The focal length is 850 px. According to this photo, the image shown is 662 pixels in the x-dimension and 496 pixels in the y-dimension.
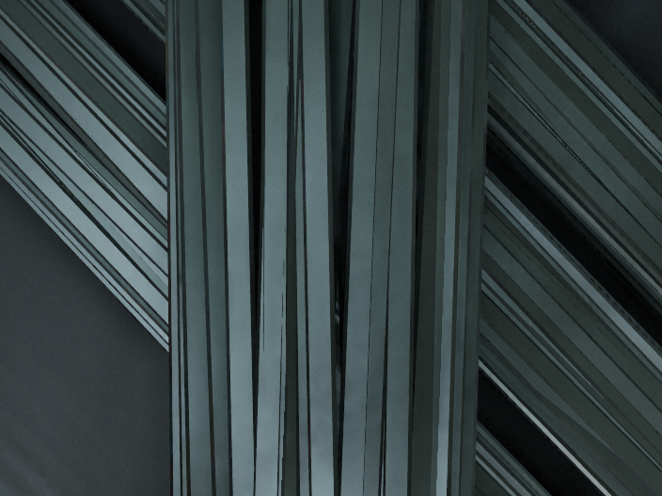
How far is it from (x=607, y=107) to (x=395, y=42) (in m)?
0.062

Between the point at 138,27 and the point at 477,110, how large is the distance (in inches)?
3.35

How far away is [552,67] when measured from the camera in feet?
0.494

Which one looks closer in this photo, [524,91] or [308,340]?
[308,340]

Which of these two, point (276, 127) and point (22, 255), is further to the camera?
point (22, 255)

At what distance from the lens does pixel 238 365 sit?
105 millimetres

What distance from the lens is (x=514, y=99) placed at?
0.151 metres

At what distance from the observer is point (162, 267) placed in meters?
0.150

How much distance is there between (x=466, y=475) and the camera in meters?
0.108

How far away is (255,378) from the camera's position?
0.346 feet

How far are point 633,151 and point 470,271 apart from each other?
59 millimetres

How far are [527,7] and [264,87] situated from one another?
2.65 inches

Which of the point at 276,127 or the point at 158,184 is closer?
the point at 276,127

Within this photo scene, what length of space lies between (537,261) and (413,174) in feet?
0.177

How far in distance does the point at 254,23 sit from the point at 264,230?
0.032 meters

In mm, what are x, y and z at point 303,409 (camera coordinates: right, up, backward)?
(-3, -20, -104)

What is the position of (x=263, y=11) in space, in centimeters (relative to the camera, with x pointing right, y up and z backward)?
(-0.8, 2.9, -10.5)

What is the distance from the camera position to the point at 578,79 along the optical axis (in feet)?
0.495

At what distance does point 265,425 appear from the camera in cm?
10.5

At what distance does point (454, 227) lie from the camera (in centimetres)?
10.7

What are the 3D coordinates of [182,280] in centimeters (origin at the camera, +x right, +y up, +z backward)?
(-1.9, -0.4, -10.8)
